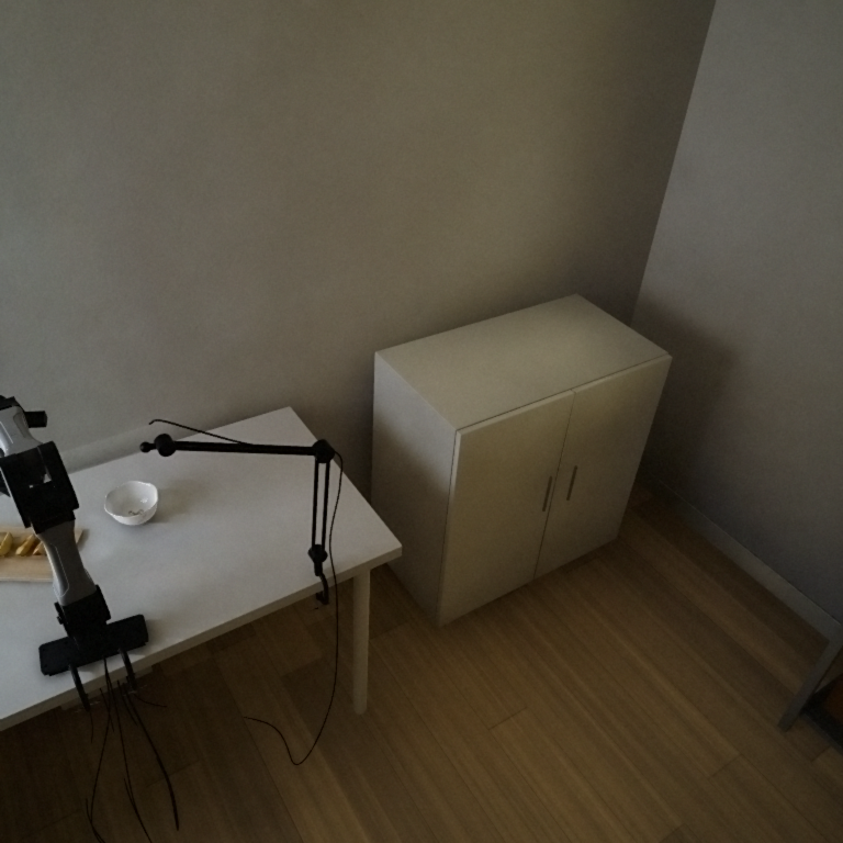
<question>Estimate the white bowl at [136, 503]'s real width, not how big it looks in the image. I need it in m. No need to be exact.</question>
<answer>0.1 m</answer>
